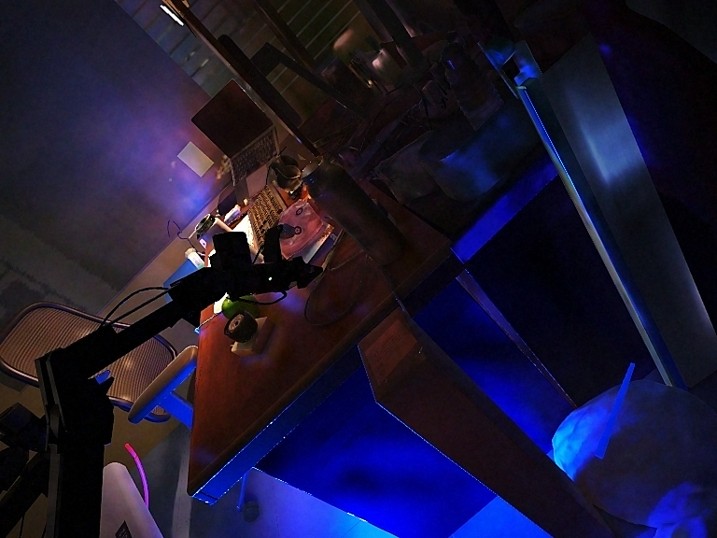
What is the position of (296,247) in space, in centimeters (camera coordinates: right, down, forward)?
(-14.7, -5.0, 100.1)

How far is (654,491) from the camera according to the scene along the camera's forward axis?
0.84 m

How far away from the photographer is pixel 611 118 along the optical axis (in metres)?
0.58

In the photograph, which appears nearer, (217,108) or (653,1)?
(653,1)

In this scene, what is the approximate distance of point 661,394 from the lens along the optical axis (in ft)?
2.99

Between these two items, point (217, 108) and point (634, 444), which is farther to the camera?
point (217, 108)

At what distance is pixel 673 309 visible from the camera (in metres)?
0.83

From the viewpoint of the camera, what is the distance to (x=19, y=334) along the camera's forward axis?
145.0 centimetres

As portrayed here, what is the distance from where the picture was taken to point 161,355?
1.78 m

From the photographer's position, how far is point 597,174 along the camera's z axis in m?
0.62

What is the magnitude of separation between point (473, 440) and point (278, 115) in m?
0.76

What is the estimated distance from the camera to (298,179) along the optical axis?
1.38m

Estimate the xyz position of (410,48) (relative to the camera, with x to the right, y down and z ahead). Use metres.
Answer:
(0.160, -0.683, 1.308)

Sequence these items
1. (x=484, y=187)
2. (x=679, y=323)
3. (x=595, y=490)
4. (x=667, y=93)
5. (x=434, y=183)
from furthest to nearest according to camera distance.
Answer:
(x=595, y=490) → (x=679, y=323) → (x=434, y=183) → (x=484, y=187) → (x=667, y=93)

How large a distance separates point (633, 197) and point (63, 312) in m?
1.86

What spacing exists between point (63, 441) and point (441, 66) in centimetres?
96.6

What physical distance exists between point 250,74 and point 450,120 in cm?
54.1
